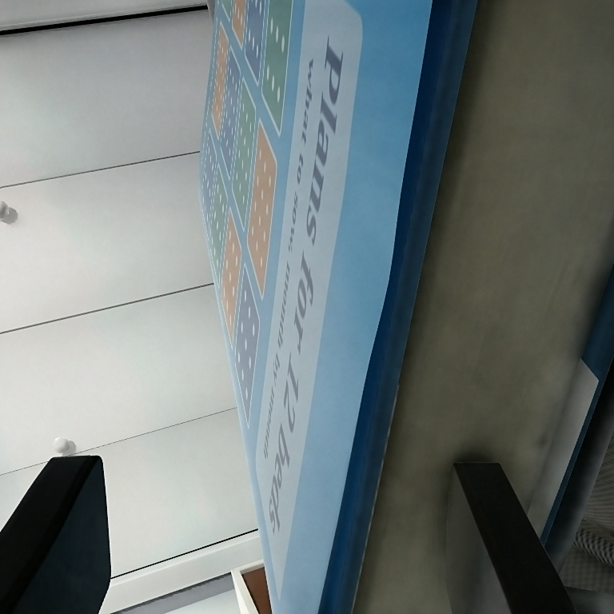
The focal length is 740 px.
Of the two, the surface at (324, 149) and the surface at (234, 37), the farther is the surface at (234, 37).
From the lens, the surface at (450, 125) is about 7.5 cm away.
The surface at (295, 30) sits 13.5 cm from the camera.
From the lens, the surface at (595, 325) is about 9.6 cm away.
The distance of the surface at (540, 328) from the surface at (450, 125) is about 3.4 cm.
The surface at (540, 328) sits 9.5 cm from the camera.
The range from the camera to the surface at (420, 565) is 11.7 cm.
